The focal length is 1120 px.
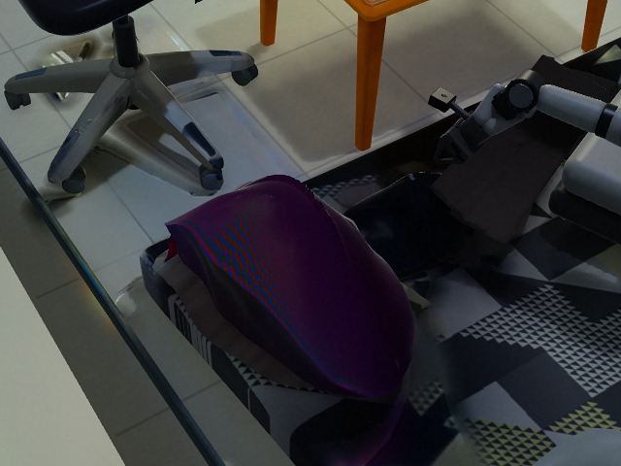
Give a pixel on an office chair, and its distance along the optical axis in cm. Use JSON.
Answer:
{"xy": [135, 77], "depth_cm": 264.5}

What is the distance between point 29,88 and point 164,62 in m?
0.342

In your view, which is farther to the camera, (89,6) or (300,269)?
(89,6)

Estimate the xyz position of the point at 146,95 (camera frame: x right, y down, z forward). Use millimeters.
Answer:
(-385, -321, 2631)

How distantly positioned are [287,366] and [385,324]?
20.2 cm

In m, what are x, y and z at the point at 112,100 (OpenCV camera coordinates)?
(-0.462, -0.309, 2.619)

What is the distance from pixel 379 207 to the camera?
7.838ft

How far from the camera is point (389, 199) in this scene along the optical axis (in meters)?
2.395

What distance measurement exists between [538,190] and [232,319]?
77.4cm

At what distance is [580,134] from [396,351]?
2.755ft

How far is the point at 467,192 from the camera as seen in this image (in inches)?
95.83

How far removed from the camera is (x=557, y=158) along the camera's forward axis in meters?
2.576

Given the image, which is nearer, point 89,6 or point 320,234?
point 320,234

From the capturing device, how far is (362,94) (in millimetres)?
2596

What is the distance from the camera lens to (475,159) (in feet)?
8.268

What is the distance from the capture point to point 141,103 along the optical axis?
265.3cm

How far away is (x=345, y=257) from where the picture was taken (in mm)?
2128
